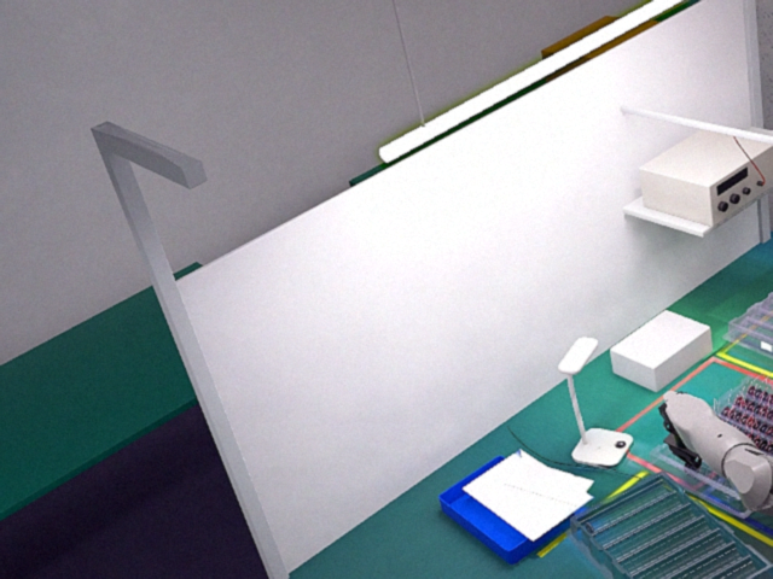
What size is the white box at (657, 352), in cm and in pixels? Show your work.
Physical span ≈ 27.6 cm
Edge pixels: (623, 377), (700, 323)
Span in the image = √((700 − 623)² + (377 − 323)²) = 94 px
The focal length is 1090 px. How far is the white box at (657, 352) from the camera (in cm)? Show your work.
Distance = focal length × physical span / span in the image = 1090 × 27.6 / 94 = 320.0 cm
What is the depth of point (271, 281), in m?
2.551
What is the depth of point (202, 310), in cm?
246.3
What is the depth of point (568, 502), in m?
2.755
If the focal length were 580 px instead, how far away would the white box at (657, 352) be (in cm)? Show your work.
Distance = focal length × physical span / span in the image = 580 × 27.6 / 94 = 170.3 cm
